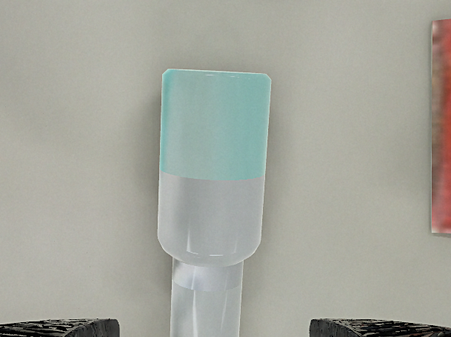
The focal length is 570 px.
Edge to edge, the small bottle at (227, 198) spans 38 mm.
In the real world, the longest dimension of the small bottle at (227, 198) is about 79 mm.
From the viewpoint of this photo, the small bottle at (227, 198) is 196 mm away.
